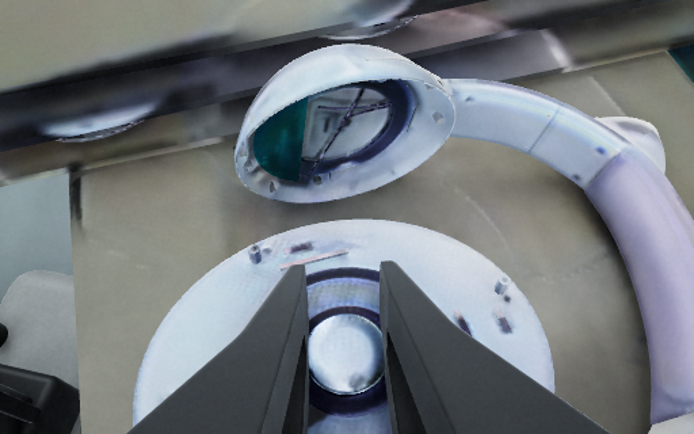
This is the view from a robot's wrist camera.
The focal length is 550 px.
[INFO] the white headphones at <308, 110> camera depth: 21.8 cm
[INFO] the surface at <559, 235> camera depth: 24.7 cm
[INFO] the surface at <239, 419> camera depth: 6.0 cm
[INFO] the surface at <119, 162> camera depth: 27.1 cm
